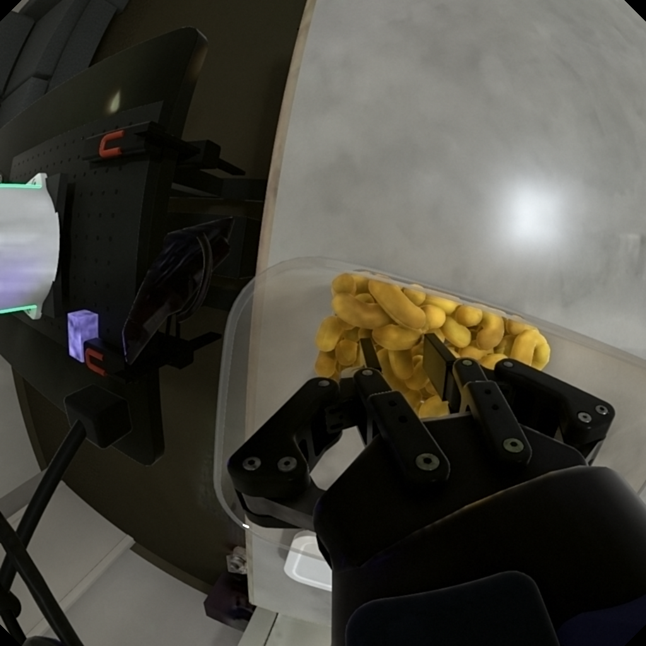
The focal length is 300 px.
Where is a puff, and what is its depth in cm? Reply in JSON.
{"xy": [405, 340], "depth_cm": 16.2}
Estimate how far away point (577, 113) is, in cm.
14.3
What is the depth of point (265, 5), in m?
0.79
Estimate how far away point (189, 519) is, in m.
1.46
